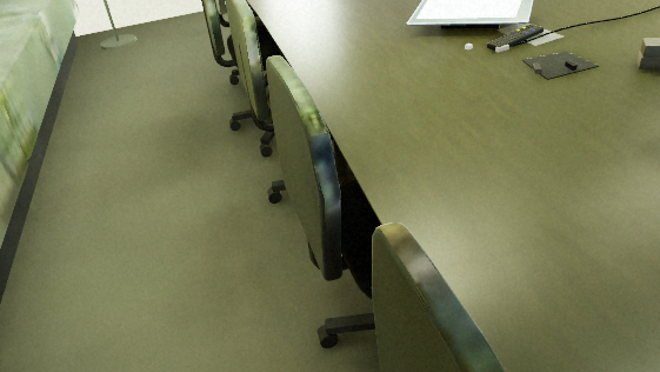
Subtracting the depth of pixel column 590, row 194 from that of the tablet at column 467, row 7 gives 649 millimeters.
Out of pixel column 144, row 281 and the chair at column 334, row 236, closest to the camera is the chair at column 334, row 236.
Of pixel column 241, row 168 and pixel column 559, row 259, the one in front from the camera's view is pixel column 559, row 259.
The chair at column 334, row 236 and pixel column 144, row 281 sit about 1125 millimeters from each other.
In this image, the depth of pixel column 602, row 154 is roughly 1000 millimeters.
